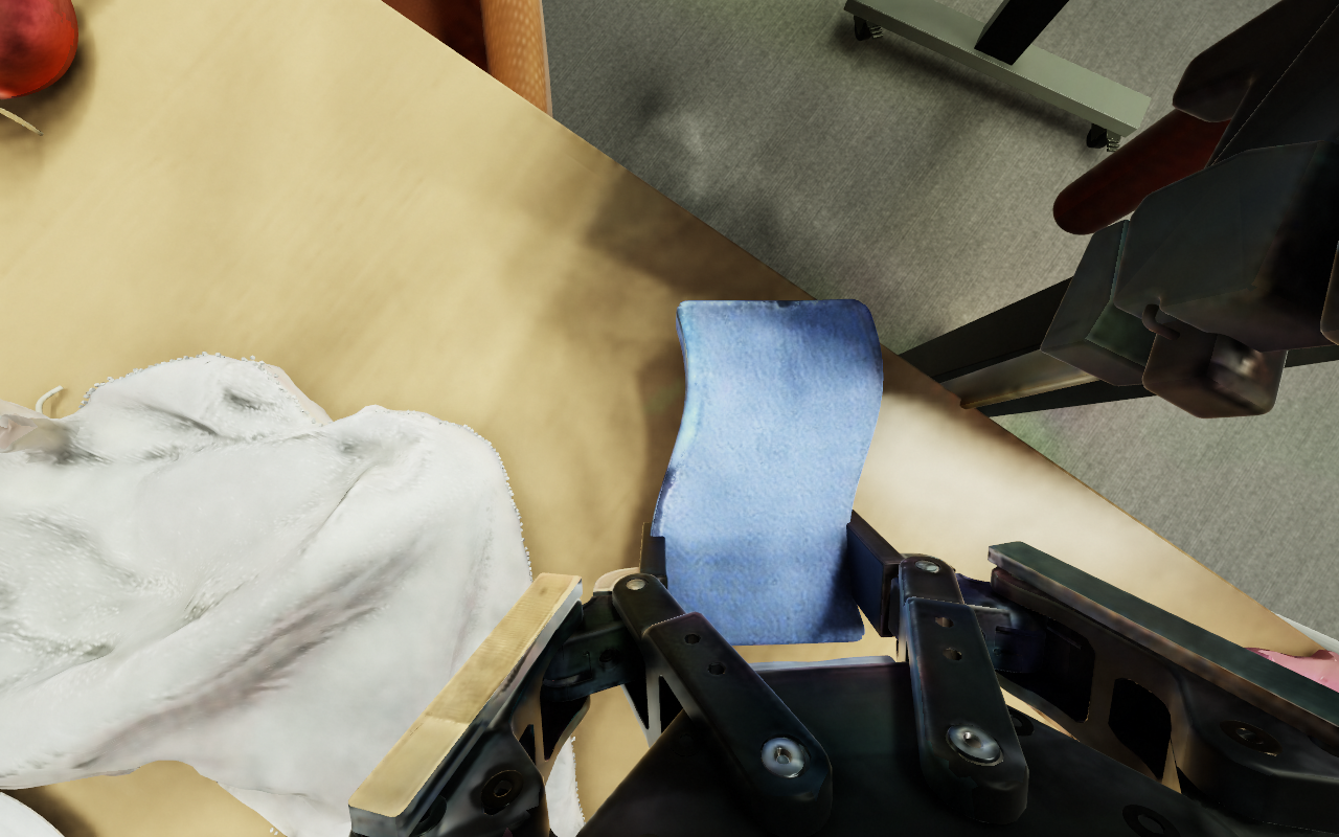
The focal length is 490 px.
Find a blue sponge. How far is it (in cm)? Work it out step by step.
Position in the image: (819, 397)
Edge pixels: (752, 645), (778, 300)
Size in pixels = sqrt((778 - 752)**2 + (645 - 300)**2) = 346 px
Real size ~ 10.6 cm
Depth = focal length * real size / size in pixels = 490 * 10.6 / 346 = 15.0 cm
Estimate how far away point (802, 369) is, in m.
0.152
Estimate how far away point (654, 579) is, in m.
0.118
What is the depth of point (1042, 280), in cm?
97.0
